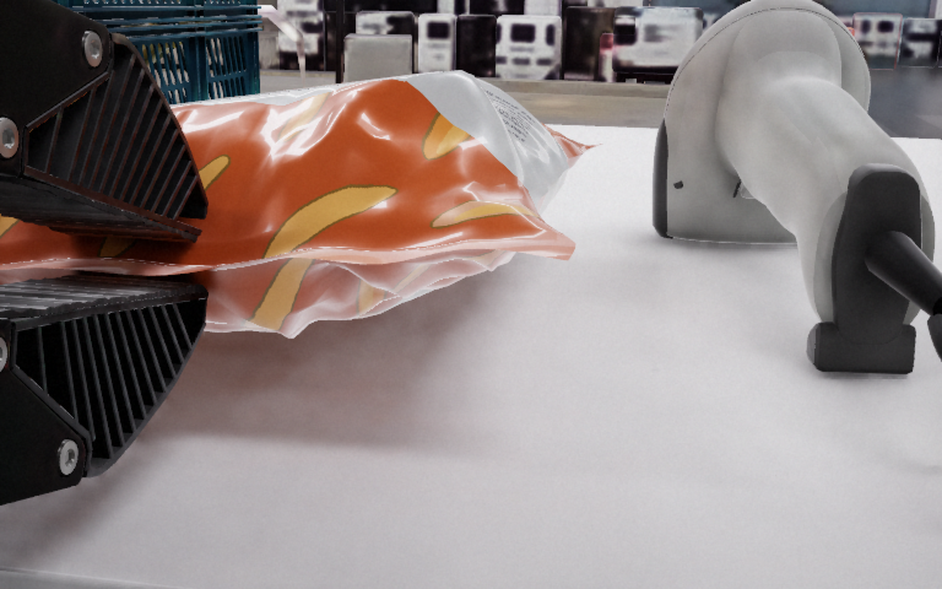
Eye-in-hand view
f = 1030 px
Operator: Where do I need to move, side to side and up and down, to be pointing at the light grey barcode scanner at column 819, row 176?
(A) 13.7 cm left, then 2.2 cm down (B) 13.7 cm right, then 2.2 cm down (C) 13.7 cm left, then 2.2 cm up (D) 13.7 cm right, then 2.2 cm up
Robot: D
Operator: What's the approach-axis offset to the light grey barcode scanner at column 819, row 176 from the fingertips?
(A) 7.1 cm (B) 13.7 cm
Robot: A
